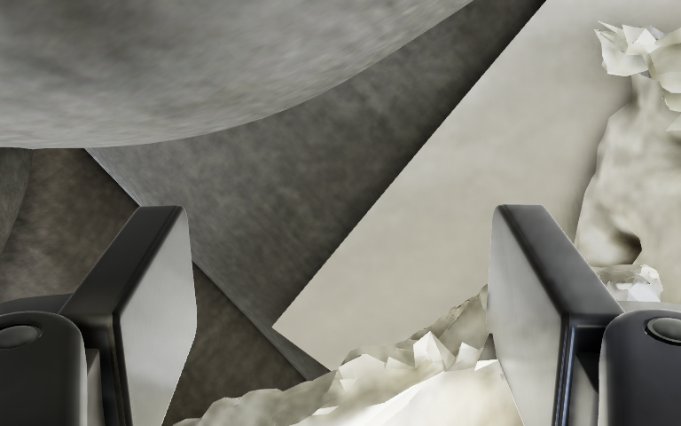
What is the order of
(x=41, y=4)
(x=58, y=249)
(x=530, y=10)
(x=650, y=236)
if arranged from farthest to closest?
1. (x=58, y=249)
2. (x=530, y=10)
3. (x=650, y=236)
4. (x=41, y=4)

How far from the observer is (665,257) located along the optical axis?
15.5 centimetres

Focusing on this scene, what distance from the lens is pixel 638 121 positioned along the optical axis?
0.565ft

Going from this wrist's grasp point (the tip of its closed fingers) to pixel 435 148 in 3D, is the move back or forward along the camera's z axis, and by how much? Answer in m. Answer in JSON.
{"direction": "forward", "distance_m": 0.077}

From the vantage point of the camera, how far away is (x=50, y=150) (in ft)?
0.822

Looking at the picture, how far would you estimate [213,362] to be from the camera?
0.839ft

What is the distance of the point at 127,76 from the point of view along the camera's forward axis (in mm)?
95

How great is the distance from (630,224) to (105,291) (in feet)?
0.424

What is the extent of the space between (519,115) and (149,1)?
123 mm

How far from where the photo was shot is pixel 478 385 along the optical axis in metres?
0.125

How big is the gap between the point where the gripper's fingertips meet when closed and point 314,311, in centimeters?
9.9

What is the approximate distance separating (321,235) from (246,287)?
0.124ft

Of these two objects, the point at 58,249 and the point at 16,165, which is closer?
the point at 16,165

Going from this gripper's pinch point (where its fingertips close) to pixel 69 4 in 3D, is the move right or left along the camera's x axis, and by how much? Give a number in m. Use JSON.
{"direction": "left", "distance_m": 0.029}

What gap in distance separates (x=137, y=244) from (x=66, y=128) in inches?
1.08

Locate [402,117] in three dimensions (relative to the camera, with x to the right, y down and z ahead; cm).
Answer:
(1.7, -2.6, 20.0)

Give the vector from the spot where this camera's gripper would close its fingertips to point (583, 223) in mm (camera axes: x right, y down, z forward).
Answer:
(59, -5, 66)

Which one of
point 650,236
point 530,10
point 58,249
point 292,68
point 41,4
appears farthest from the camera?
point 58,249

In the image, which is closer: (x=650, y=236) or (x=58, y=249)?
(x=650, y=236)

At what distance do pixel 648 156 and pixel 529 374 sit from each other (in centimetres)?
9.8

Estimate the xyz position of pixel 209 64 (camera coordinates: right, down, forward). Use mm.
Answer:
(-18, -20, 99)

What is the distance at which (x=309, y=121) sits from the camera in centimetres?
20.7

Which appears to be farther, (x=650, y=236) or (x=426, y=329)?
(x=650, y=236)

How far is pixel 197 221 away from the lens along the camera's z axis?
233 millimetres

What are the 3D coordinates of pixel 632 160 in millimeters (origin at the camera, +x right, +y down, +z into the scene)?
(68, -12, 172)

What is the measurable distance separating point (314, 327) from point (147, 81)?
0.418 feet

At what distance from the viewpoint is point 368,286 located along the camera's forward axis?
0.679 ft
